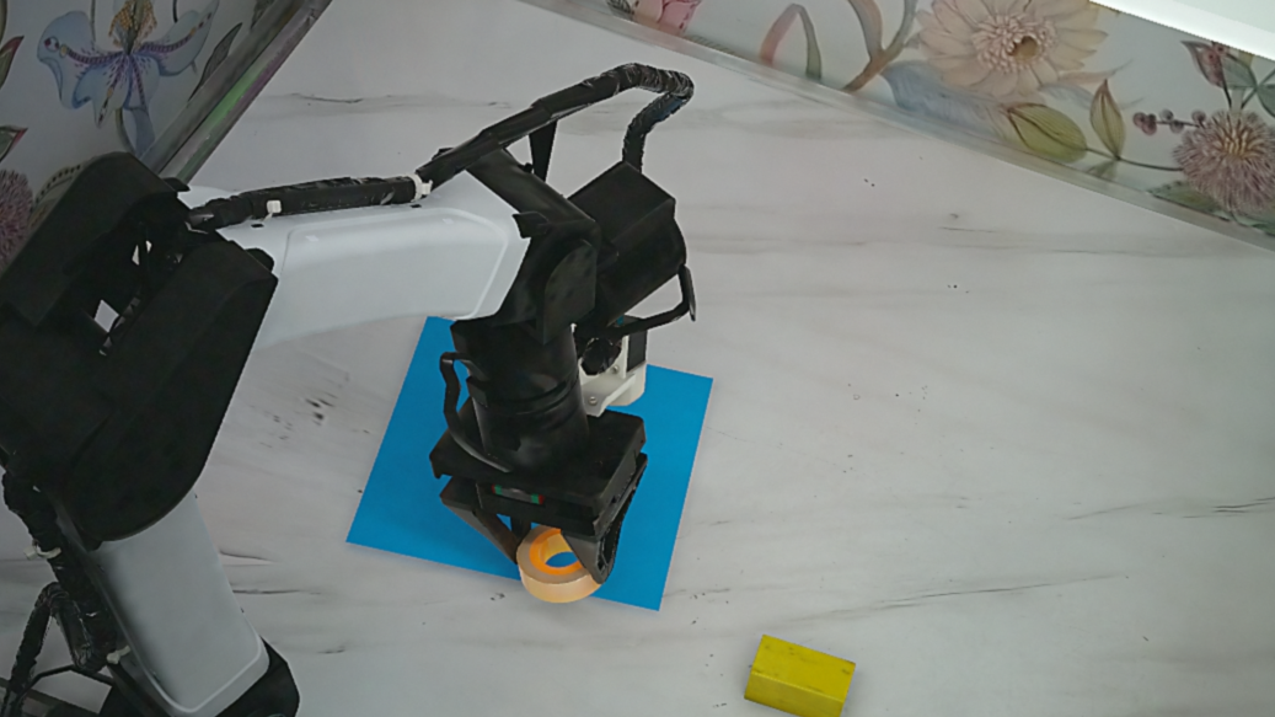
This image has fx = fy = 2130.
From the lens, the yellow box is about 4 feet away.
